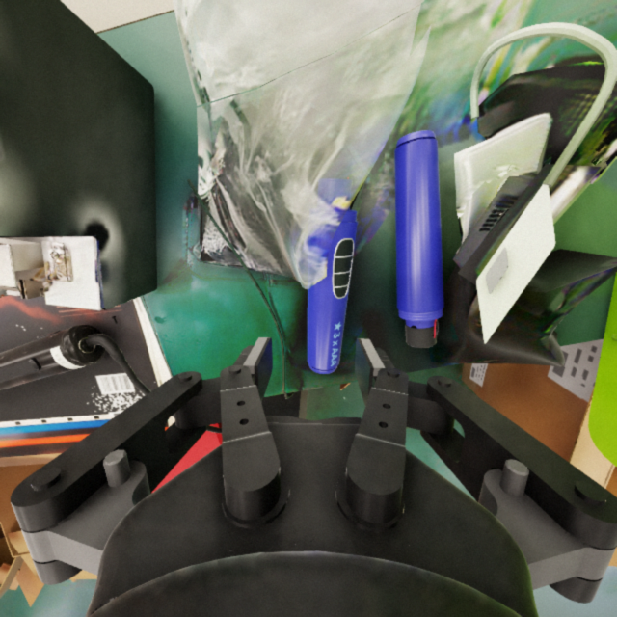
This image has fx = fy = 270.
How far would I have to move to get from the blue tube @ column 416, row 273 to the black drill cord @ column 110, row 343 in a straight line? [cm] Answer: 29.0 cm
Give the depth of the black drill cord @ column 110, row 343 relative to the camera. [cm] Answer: 26.1 cm
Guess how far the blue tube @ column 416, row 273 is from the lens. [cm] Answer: 22.8 cm
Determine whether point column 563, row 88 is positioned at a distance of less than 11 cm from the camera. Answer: No
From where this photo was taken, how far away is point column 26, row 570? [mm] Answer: 988 mm
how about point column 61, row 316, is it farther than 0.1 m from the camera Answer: Yes
